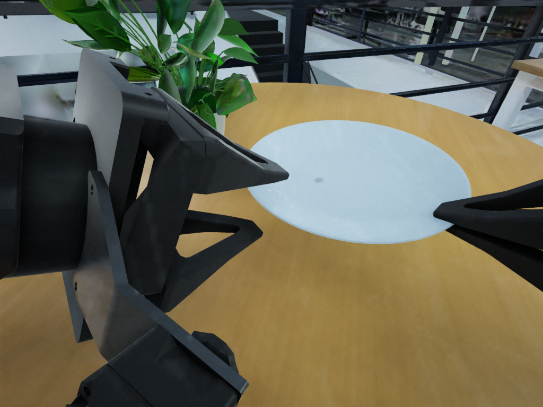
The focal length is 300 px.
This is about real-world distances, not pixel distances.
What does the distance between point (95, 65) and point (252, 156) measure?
8.3 centimetres

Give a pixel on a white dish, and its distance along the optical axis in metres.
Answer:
(363, 167), 0.244 metres

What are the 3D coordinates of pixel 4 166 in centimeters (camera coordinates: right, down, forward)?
(-6.7, -0.9, 7.7)

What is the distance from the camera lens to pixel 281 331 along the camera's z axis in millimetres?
293

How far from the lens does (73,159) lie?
9.7cm

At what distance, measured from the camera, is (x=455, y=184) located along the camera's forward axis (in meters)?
0.209

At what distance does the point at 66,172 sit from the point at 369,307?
0.302 metres

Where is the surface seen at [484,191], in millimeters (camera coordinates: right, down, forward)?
(341, -19, 488)

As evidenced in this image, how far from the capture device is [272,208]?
185 millimetres

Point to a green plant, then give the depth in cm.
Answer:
(95, 18), 35.5 cm

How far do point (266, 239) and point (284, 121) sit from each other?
0.368 metres

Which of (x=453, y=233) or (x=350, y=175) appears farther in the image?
(x=350, y=175)

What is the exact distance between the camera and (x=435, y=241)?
0.395 meters

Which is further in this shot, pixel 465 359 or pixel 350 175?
pixel 465 359

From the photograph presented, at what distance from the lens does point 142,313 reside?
7.2cm

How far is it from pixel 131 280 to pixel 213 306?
211mm

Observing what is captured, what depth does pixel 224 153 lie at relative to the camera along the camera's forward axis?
10.8cm

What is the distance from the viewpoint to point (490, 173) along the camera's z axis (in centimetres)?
53.1

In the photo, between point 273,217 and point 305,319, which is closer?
point 305,319
